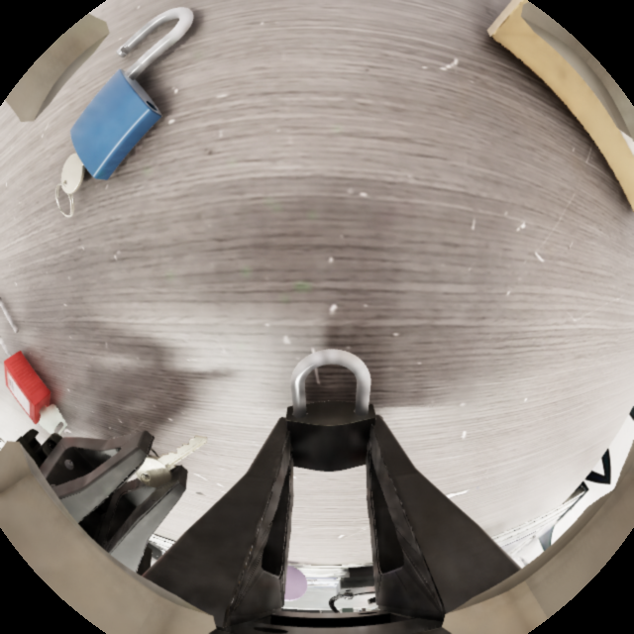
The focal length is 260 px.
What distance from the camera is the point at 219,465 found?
0.421ft

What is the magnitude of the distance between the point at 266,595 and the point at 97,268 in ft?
0.45

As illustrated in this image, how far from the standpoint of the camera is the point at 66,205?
0.254ft

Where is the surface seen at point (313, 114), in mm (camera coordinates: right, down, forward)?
(-1, -69, 70)

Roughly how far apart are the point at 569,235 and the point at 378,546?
0.511 feet

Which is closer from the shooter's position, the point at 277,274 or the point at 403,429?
the point at 277,274

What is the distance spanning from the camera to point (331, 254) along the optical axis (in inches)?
3.46

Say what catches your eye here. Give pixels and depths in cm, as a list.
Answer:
- blue padlock [102, 120]: 5.4 cm
- red padlock [27, 377]: 10.4 cm
- black padlock [312, 424]: 8.3 cm

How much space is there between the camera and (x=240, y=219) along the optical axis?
8.4 cm

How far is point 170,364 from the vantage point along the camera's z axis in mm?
105

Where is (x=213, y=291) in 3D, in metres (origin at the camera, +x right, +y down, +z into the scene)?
(-0.039, -0.009, 0.093)

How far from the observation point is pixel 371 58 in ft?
0.20

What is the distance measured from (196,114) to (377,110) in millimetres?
65

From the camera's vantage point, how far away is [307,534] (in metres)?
0.16

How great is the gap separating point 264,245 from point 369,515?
0.349 feet

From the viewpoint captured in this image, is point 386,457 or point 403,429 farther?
point 403,429

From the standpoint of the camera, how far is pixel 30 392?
101 millimetres
